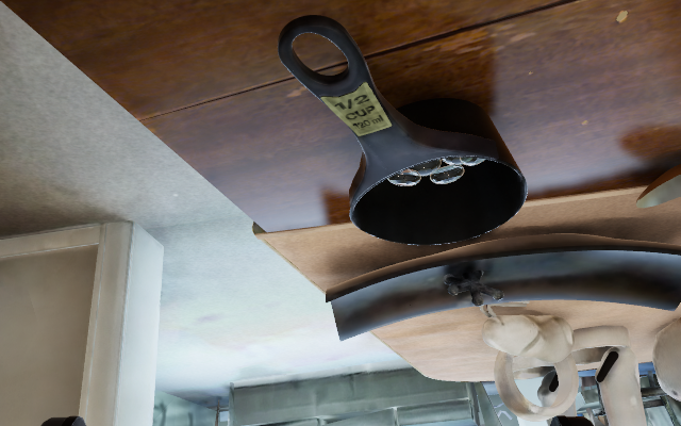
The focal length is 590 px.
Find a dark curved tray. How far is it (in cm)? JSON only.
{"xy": [421, 290], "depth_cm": 44.4}
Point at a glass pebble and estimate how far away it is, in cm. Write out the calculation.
Location: (447, 171)
Endpoints: (429, 178), (463, 170)
Size in pixels = √((463 − 429)² + (178 − 170)²) = 35 px
Physical size ≈ 1.7 cm
Distance from the camera = focal length × physical size / size in pixels = 590 × 1.7 / 35 = 28.7 cm
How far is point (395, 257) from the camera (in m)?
0.428
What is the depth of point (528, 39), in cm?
23.5
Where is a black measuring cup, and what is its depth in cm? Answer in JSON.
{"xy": [484, 194], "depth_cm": 30.2}
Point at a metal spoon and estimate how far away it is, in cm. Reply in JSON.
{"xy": [648, 198], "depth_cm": 34.0}
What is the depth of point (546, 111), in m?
0.280
